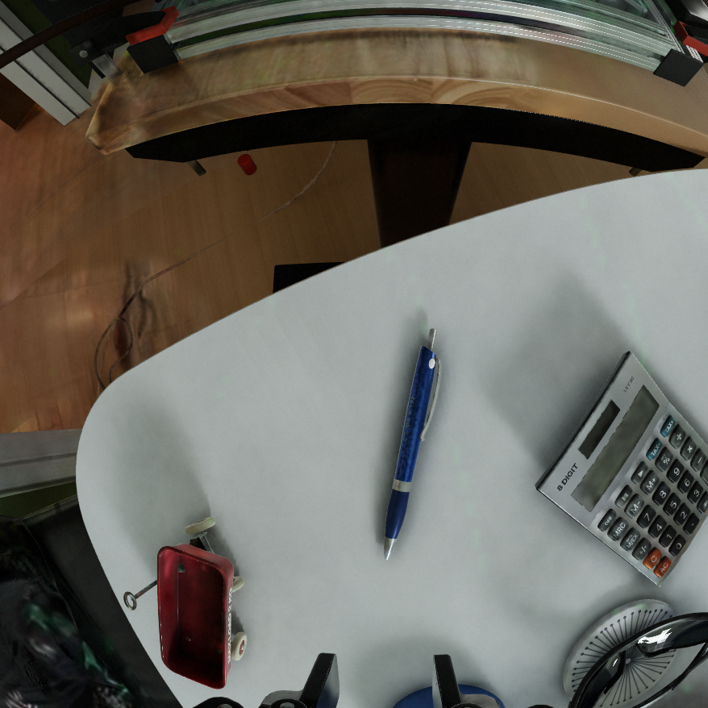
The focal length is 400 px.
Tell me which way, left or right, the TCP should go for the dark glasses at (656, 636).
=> Going by the photo, right.
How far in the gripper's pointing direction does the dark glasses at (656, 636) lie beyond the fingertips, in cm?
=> Around 9.2 centimetres to go.
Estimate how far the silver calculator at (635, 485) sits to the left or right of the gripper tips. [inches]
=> Estimate: 6.0 inches to the right.
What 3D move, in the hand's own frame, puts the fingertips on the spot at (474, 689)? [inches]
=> Measured from the fingertips in the gripper's frame, the spot at (474, 689) lies 2.3 inches to the right, 3.3 inches down and 4.1 inches forward.
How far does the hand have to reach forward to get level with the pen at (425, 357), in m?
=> Estimated 0.075 metres.
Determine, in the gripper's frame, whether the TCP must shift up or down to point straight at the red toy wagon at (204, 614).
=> It's down.
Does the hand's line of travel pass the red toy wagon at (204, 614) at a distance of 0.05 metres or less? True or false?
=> false
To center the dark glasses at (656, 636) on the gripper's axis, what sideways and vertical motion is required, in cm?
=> The gripper should go 19.6 centimetres to the right and 5.9 centimetres down.
